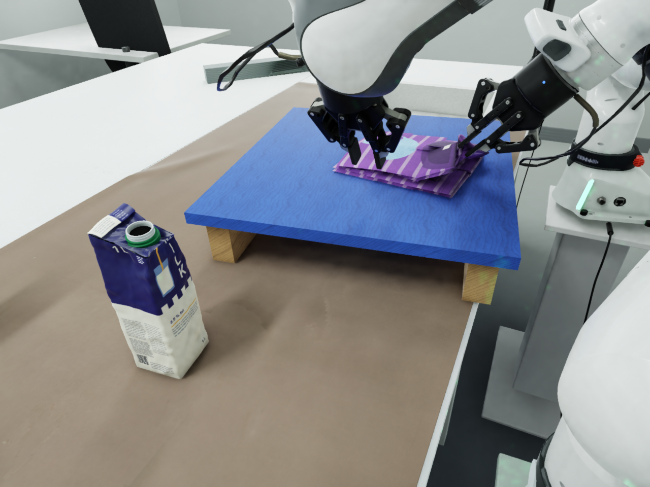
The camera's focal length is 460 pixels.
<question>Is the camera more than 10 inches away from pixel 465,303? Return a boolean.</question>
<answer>True</answer>
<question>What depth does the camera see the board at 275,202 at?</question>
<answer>28.2 inches.</answer>
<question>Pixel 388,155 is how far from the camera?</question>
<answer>31.0 inches.</answer>
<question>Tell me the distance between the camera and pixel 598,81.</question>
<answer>23.1 inches.</answer>
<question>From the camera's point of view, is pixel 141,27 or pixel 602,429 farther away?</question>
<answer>Pixel 141,27.</answer>
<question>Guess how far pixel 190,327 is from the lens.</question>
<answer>22.0 inches.</answer>
